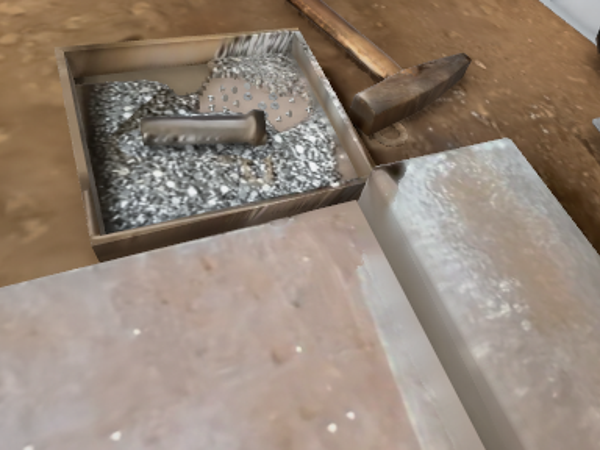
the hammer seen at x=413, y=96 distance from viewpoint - 35 centimetres
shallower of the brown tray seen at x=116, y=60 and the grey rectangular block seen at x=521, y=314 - The grey rectangular block
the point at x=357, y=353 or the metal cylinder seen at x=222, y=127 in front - The point at x=357, y=353
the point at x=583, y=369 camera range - 22 centimetres
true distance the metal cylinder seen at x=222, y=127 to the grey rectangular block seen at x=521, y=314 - 22 centimetres
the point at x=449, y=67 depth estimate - 38 centimetres
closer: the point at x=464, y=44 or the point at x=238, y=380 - The point at x=238, y=380
